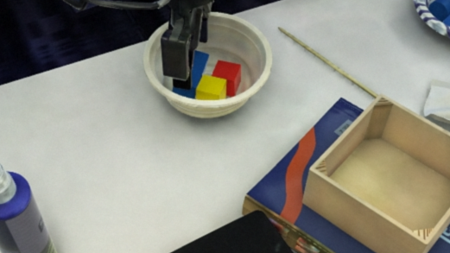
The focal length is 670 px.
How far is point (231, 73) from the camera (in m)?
0.818
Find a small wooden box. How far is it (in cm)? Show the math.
Position in the image: (378, 203)
Opposite edges: (352, 237), (431, 121)
Size in pixels = √((431 − 352)² + (237 − 121)²) = 140 px
Physical size ≈ 14.5 cm
Distance from the camera = focal length × physical size ÷ size in pixels = 670 × 14.5 ÷ 140 = 69.4 cm
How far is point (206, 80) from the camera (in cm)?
81.2
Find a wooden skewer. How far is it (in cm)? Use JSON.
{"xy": [326, 60], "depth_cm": 87.2}
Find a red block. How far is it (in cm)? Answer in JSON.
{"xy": [231, 75], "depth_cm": 81.7}
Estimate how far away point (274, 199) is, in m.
0.707
